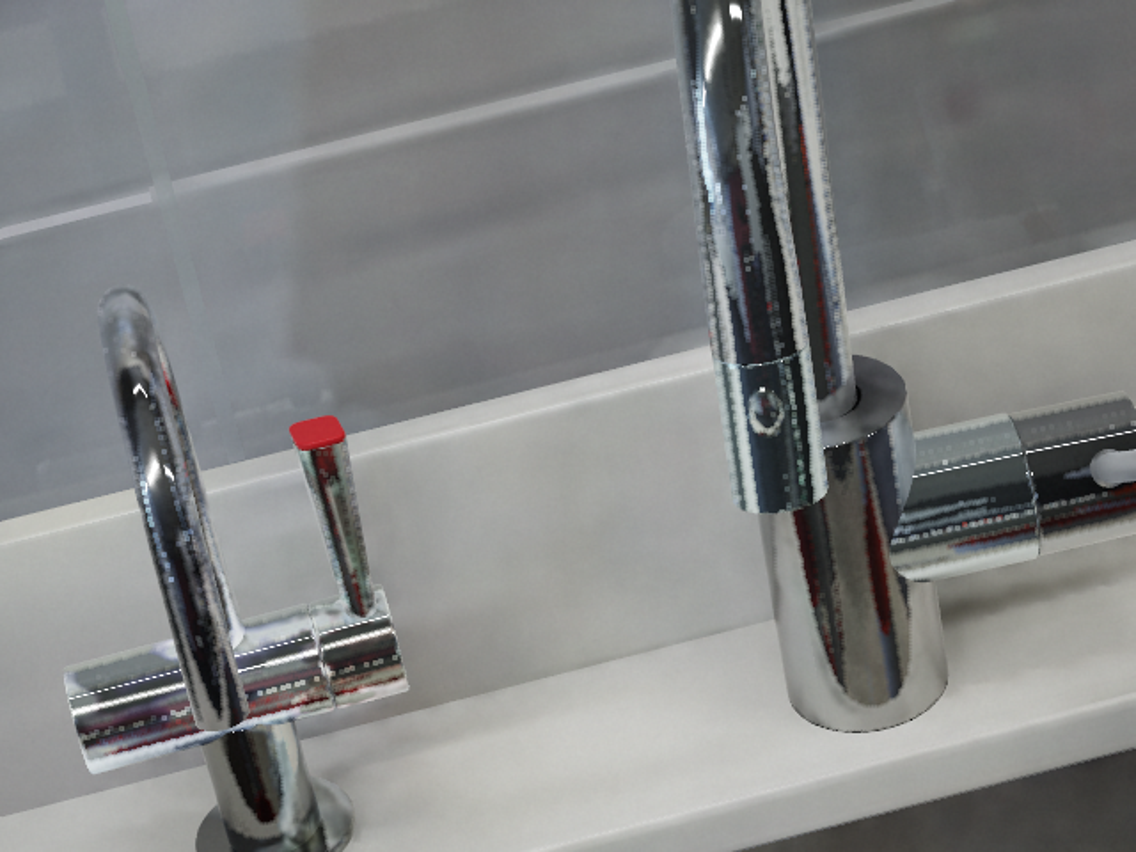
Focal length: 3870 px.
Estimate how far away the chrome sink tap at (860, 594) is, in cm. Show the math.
Actual span ≈ 11.0 cm
Edge pixels: (793, 706), (966, 420)
Span in pixels = √((966 − 793)² + (706 − 420)²) = 334 px
Depth = focal length × actual span / span in pixels = 3870 × 11.0 / 334 = 127.5 cm
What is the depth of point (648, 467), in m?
1.259
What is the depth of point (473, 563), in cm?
126.5
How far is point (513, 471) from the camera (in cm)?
125.0
